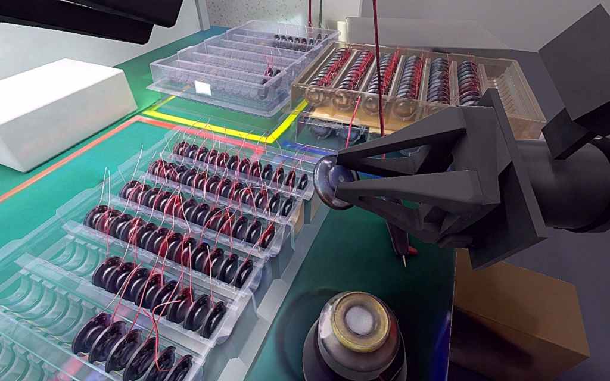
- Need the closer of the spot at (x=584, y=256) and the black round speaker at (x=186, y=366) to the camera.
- The black round speaker at (x=186, y=366)
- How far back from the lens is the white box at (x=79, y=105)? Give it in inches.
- Approx. 22.0 inches
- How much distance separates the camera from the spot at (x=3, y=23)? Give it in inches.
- Approx. 24.9 inches
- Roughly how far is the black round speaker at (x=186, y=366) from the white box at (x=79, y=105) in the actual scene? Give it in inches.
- Approx. 20.7 inches
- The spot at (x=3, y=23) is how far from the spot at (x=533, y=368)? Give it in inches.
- Approx. 59.2 inches
